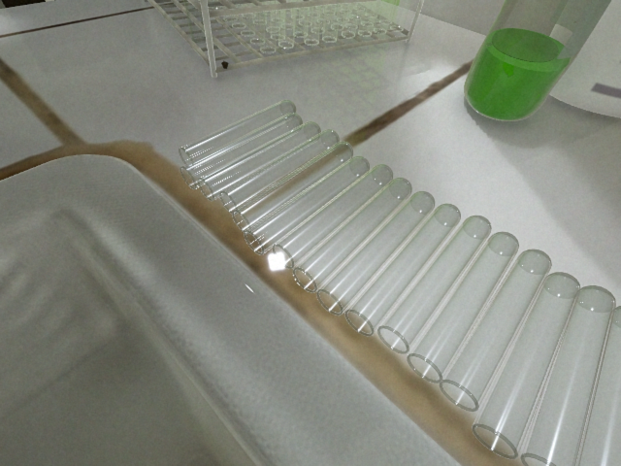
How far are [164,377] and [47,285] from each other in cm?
8.2

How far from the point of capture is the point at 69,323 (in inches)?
5.07

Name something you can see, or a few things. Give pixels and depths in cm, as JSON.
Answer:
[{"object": "clear rack", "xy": [303, 21], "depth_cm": 23.2}, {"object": "clear bottle", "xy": [520, 68], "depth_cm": 17.2}, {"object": "glass tube", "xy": [382, 303], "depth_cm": 10.2}]

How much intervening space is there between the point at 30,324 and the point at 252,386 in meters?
0.099

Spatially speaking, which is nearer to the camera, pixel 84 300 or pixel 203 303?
pixel 203 303

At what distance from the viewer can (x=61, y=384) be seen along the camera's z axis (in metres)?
0.128

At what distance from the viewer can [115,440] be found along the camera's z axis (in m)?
0.177

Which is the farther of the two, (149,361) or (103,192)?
(149,361)

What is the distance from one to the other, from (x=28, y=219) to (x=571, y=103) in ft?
1.060

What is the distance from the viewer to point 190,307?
0.104m

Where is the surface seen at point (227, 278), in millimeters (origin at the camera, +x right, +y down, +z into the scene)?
(-30, 16, 112)

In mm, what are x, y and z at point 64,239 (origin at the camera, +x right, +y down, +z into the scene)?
(-100, 3, 127)

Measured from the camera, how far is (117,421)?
0.169 meters

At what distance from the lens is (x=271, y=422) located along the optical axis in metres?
0.085

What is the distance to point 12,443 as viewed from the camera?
0.124 metres

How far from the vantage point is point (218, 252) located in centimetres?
11.9

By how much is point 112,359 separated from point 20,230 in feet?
0.217

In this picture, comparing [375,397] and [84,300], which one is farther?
[84,300]
